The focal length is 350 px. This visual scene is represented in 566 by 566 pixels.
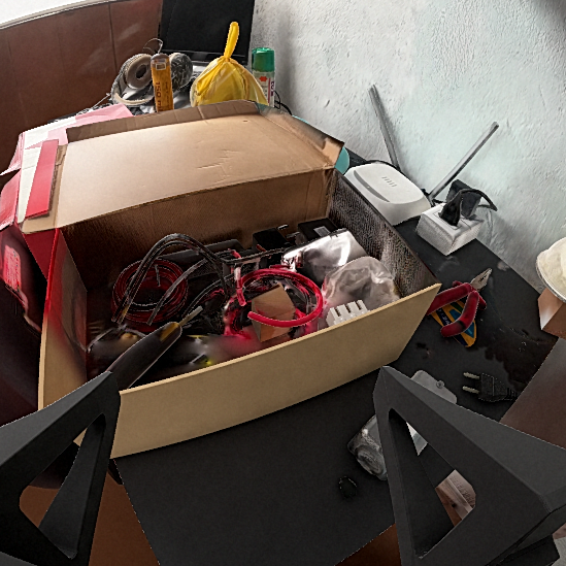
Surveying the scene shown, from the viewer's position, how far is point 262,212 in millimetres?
420

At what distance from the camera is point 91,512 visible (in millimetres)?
79

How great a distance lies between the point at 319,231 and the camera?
0.431 meters

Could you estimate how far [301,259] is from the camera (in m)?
0.365

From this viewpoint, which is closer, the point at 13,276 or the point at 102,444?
the point at 102,444

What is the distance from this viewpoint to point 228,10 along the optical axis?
2.506ft

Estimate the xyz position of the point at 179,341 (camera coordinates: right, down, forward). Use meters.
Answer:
(-0.104, 0.061, 0.344)

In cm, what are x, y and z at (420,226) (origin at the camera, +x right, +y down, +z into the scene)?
(22.4, -8.8, 53.6)

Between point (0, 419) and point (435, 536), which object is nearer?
point (435, 536)

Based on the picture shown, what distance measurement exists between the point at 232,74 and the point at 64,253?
483 millimetres

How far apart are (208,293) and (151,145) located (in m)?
0.218

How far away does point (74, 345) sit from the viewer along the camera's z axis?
29.0cm

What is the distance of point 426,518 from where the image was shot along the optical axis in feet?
0.268

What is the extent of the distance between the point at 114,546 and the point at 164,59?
4.218 ft

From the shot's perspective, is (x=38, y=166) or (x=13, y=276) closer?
(x=38, y=166)

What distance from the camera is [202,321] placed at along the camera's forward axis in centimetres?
37.0

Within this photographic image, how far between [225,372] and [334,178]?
288 millimetres
